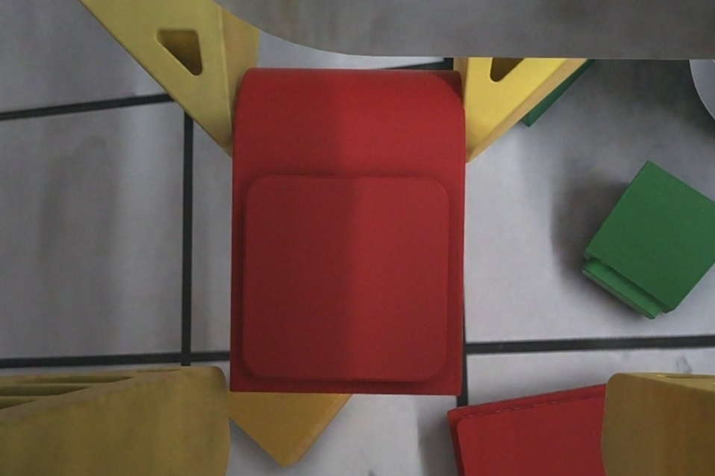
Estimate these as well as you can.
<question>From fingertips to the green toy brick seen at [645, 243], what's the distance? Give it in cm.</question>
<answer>13.6 cm</answer>
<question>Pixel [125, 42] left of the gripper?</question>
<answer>yes</answer>
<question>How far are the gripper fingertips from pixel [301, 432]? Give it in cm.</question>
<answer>14.3 cm</answer>
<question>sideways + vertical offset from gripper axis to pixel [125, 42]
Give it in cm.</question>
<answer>4.0 cm to the left / 5.0 cm up</answer>
